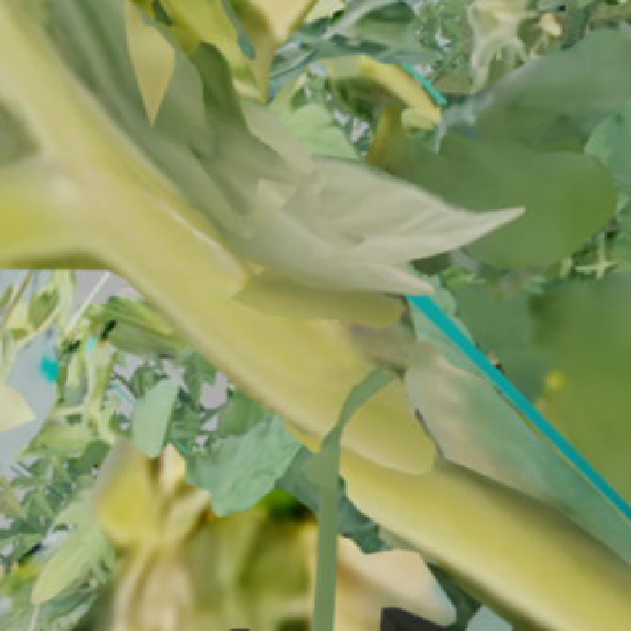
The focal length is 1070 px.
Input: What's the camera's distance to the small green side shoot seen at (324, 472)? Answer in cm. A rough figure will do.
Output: I'd estimate 15 cm.
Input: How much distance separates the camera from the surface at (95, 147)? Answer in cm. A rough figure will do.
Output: About 14 cm.
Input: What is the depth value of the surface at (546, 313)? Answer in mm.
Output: About 351 mm from the camera.
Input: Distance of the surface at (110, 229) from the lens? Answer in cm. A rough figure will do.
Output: The depth is 14 cm.
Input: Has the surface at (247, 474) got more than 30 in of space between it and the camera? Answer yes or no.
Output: No.
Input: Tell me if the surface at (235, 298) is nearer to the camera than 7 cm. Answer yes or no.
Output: No.
